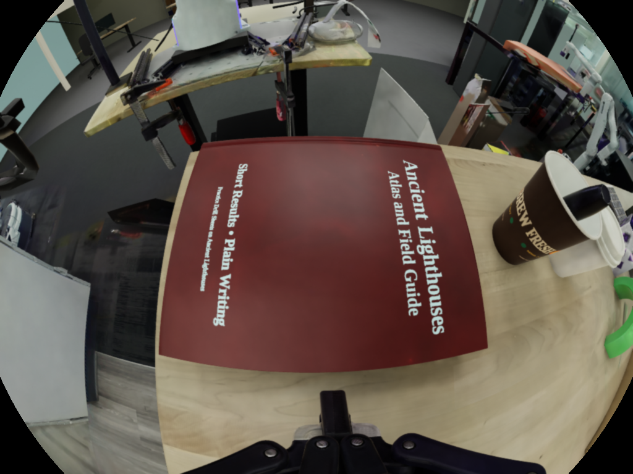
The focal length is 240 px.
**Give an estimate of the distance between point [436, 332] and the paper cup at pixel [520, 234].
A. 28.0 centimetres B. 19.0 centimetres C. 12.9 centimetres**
C

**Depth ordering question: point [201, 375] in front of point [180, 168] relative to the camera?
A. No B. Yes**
B

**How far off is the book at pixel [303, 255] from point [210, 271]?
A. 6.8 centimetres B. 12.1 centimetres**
A

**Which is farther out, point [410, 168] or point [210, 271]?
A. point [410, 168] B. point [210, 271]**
A

